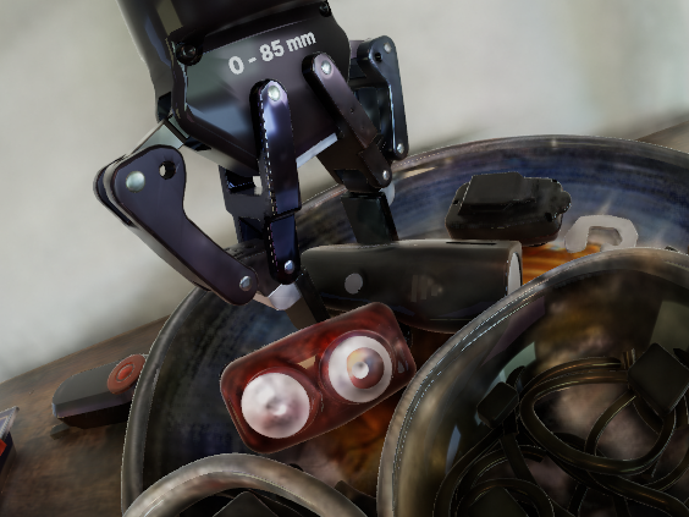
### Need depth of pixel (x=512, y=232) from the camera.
About 157 millimeters

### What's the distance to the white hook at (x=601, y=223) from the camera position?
About 152 millimeters

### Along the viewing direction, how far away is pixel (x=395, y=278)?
About 127 millimeters

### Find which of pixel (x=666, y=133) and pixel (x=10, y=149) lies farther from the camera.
Pixel (x=666, y=133)

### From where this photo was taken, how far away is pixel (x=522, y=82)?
About 222 millimeters

